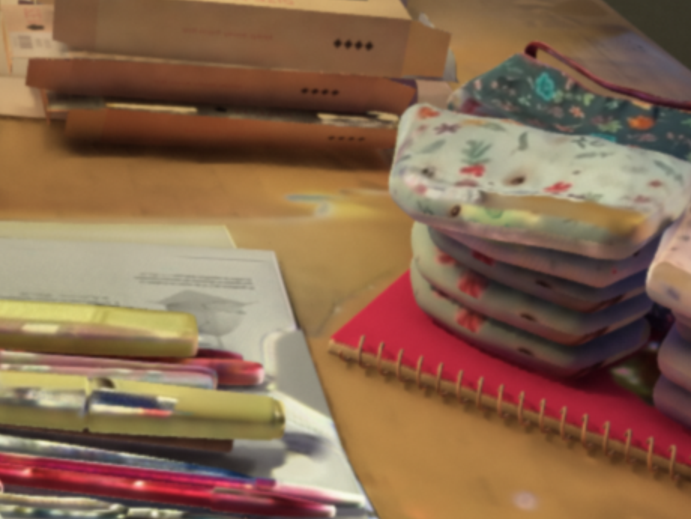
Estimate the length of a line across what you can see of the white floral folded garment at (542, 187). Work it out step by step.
True size ≈ 12.6 cm
Opposite edges: (393, 157), (680, 215)
Size in the image = sqrt((680 - 393)^2 + (215 - 157)^2) = 293 px
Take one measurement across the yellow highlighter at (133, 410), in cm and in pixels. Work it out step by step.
True size ≈ 2.2 cm
Opposite edges: (132, 434), (136, 380)
Size in the image = sqrt((136 - 132)^2 + (434 - 380)^2) = 54 px
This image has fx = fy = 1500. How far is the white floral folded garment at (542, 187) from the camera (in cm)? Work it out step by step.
Depth = focal length * true size / size in the image = 1500 * 12.6 / 293 = 64.5 cm
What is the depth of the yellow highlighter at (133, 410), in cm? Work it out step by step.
Depth = focal length * true size / size in the image = 1500 * 2.2 / 54 = 61.1 cm
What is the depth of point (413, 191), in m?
0.648
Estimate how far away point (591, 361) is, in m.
0.664
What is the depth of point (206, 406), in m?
0.575
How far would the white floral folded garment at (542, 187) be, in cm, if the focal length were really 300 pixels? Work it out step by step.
Depth = focal length * true size / size in the image = 300 * 12.6 / 293 = 12.9 cm
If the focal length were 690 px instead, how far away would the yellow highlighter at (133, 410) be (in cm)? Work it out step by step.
Depth = focal length * true size / size in the image = 690 * 2.2 / 54 = 28.1 cm
